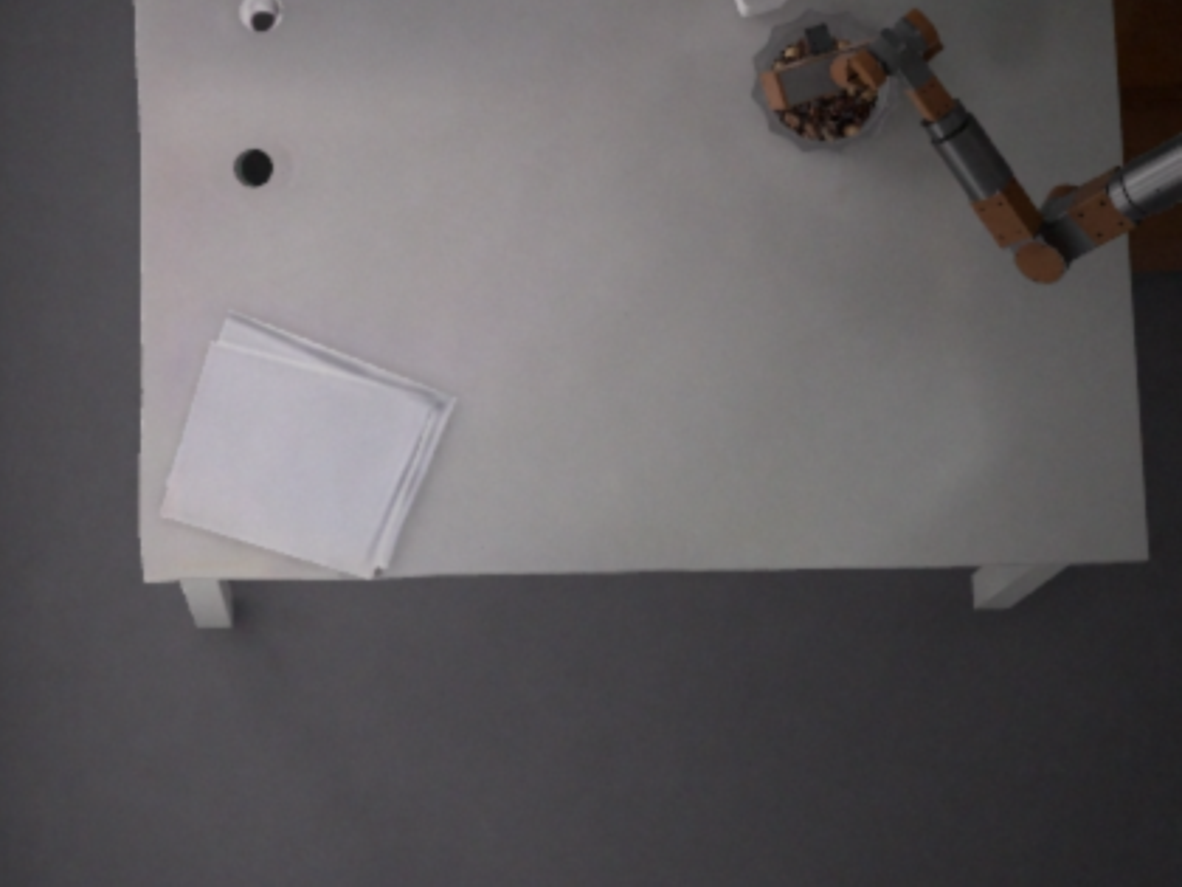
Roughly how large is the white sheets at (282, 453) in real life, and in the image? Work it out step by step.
Actual size ≈ 27.3 cm
Endpoints: (186, 424), (402, 489)
Apparent size = √((402 − 186)² + (489 − 424)²) = 226 px
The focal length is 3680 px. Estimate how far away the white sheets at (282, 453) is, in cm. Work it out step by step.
Depth = focal length × actual size / apparent size = 3680 × 27.3 / 226 = 444.5 cm
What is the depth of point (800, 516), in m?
4.406
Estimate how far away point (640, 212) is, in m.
4.479
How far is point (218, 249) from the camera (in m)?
4.482
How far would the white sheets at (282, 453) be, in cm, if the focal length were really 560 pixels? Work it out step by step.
Depth = focal length × actual size / apparent size = 560 × 27.3 / 226 = 67.6 cm
